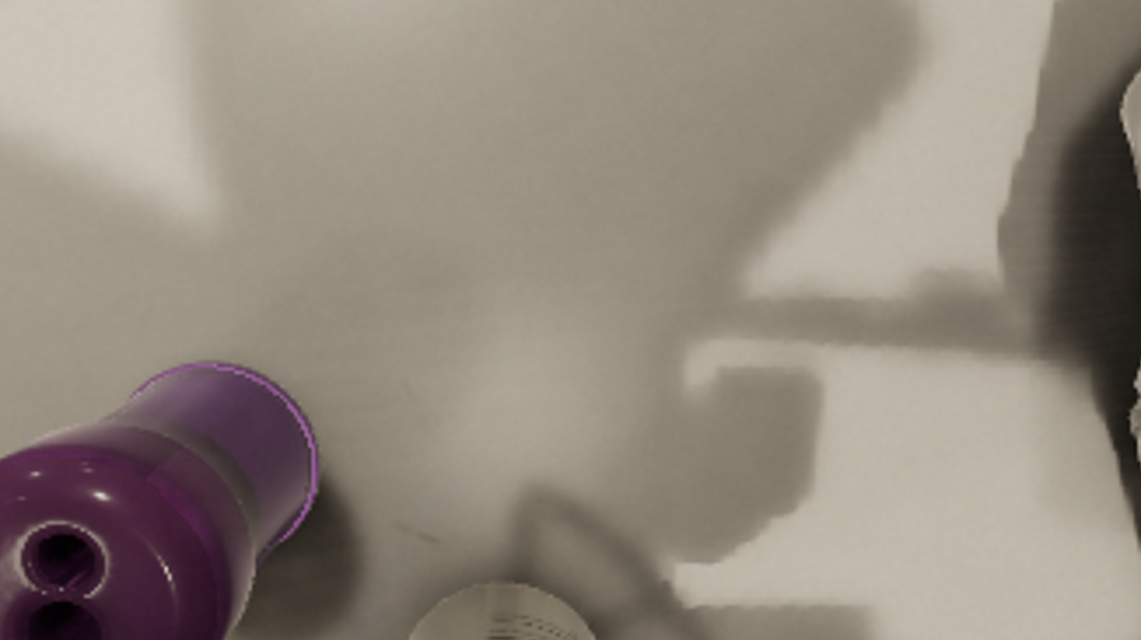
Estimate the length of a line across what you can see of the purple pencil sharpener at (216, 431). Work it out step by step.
Real size ≈ 4.5 cm
Endpoints: (154, 374), (307, 513)
Apparent size = √((307 - 154)² + (513 - 374)²) = 207 px
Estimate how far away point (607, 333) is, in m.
0.158
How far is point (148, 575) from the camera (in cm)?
10.4
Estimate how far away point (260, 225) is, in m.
0.154
